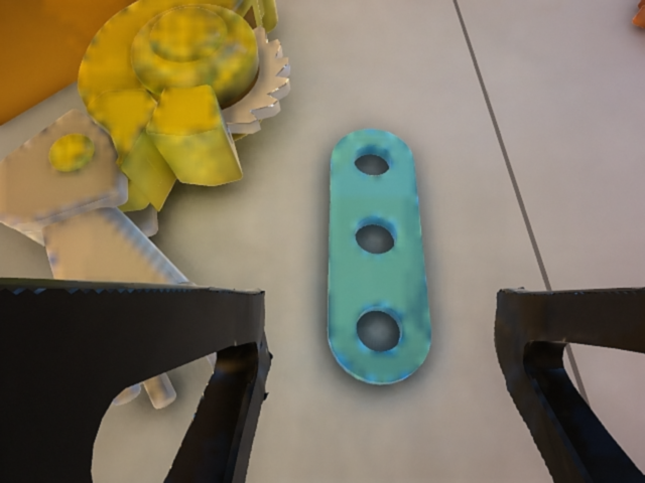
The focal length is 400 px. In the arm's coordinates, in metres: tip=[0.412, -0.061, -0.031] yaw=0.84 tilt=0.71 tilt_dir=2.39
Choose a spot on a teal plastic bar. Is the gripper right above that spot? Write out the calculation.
Teal plastic bar: pixel (349, 266)
Spot straight below the gripper: (358, 364)
Offset right in the image: about -0.002 m
Offset up in the image: about 0.034 m
Image right, in the arm's axes = (cos(yaw), sin(yaw)) = (cos(0.84), sin(0.84)) = (0.667, 0.745)
Image up, in the arm's axes = (-sin(yaw), cos(yaw)) = (-0.745, 0.667)
Move = offset right * image right + offset up * image up = -0.002 * (0.667, 0.745) + 0.034 * (-0.745, 0.667) = (-0.027, 0.021) m
Goal = tip + move = (0.412, -0.061) + (-0.027, 0.021) = (0.385, -0.040) m
Length of the move = sqrt((-0.027)^2 + 0.021^2) = 0.034 m
Lined up (within 0.02 m)? 0.034 >= 0.02, so no
